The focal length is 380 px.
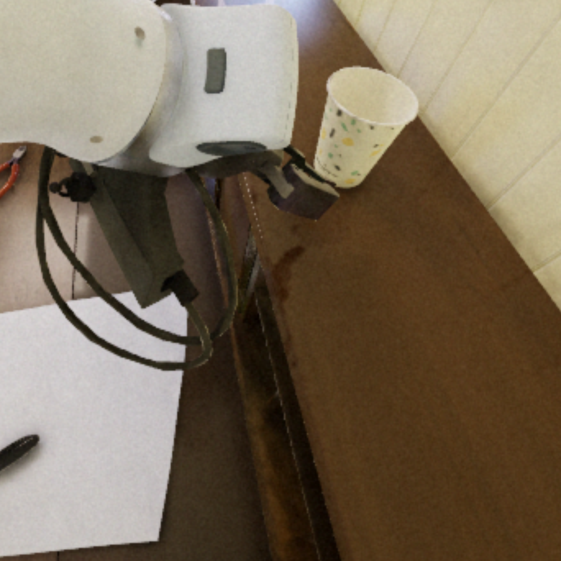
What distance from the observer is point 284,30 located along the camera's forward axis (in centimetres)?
14.3

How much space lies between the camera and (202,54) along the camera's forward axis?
5.85 inches

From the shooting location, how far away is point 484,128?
1.432ft

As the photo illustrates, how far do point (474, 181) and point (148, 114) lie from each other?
1.469ft

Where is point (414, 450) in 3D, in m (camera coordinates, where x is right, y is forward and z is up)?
(0.093, 0.325, -0.111)

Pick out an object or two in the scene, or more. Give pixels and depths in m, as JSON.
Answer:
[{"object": "patterned paper cup", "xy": [355, 133], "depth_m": 0.331}, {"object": "white paper sheet", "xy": [110, 445], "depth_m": 0.509}]

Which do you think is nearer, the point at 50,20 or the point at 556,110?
the point at 50,20

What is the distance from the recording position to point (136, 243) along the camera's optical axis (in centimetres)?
21.5

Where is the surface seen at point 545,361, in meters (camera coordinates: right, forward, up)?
(0.226, 0.376, -0.057)

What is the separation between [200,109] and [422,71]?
0.476 m

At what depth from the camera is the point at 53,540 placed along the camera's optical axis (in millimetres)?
469

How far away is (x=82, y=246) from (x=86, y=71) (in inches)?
21.27

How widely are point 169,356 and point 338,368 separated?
0.303 m

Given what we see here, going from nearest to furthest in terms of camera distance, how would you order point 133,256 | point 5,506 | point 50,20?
1. point 50,20
2. point 133,256
3. point 5,506

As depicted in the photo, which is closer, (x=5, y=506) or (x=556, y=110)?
(x=556, y=110)

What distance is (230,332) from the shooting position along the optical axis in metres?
0.590

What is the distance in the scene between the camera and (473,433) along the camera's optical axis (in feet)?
1.110

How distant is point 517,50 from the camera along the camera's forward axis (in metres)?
0.369
